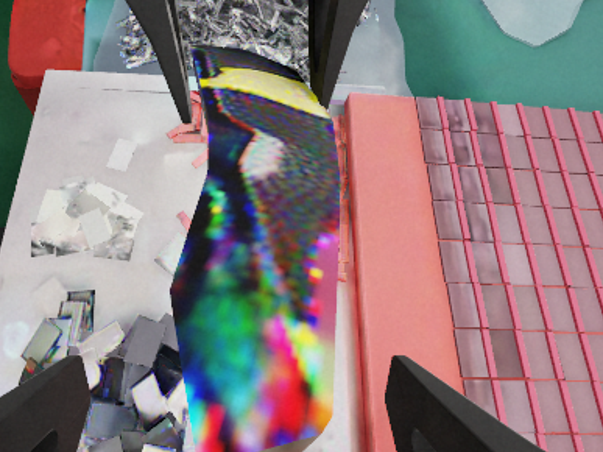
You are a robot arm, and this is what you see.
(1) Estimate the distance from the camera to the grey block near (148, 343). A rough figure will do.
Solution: 10 inches
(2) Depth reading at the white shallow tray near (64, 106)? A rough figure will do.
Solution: 12 inches
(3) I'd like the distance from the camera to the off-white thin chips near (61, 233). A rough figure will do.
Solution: 11 inches
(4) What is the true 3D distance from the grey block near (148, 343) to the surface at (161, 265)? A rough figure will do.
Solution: 2 inches
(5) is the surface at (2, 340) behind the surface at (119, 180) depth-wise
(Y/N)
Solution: N
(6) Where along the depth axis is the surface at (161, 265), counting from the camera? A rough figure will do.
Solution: 11 inches
